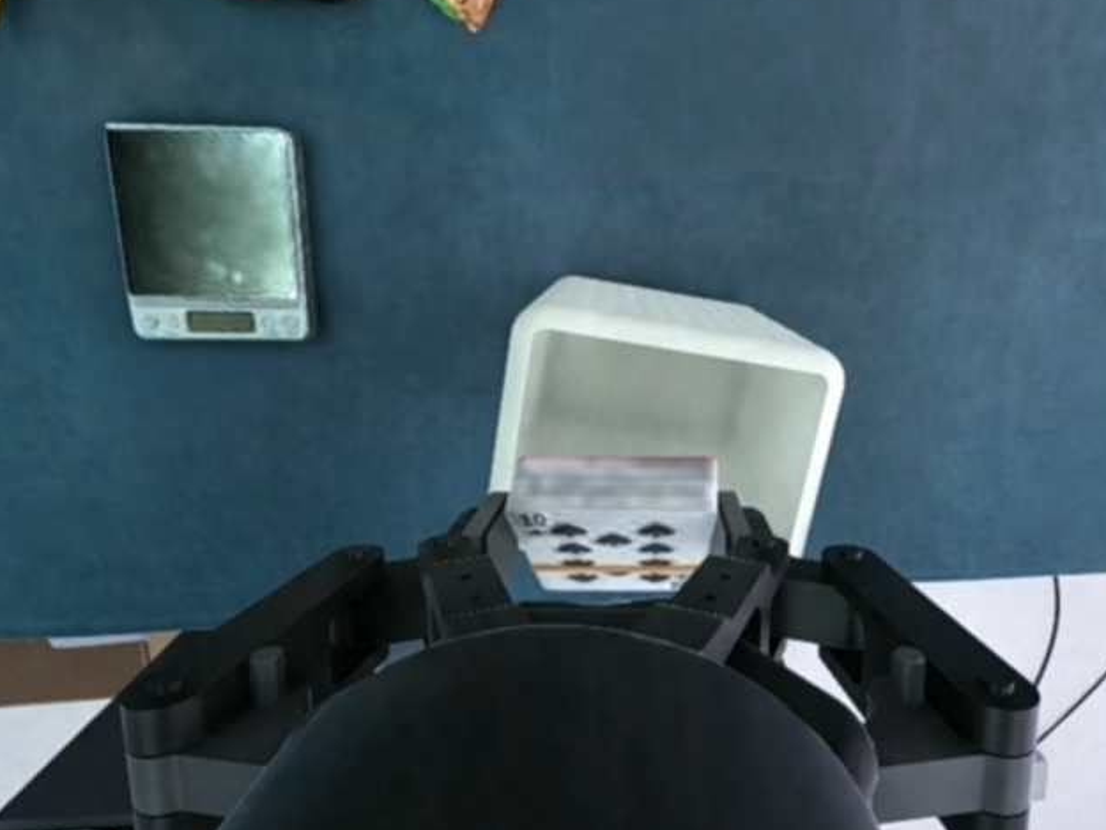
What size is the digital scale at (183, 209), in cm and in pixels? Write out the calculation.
Physical size ≈ 12.6 cm
Edge pixels: (202, 125), (219, 339)
Size in the image = √((219 − 202)² + (339 − 125)²) = 215 px
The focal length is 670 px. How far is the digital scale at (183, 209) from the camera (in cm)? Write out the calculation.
Depth = focal length × physical size ÷ size in the image = 670 × 12.6 ÷ 215 = 39.3 cm
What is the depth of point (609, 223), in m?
0.43
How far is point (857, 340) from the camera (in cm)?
45.9
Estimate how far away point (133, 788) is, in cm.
9.7
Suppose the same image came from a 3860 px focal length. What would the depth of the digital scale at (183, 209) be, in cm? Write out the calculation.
Depth = focal length × physical size ÷ size in the image = 3860 × 12.6 ÷ 215 = 226.2 cm
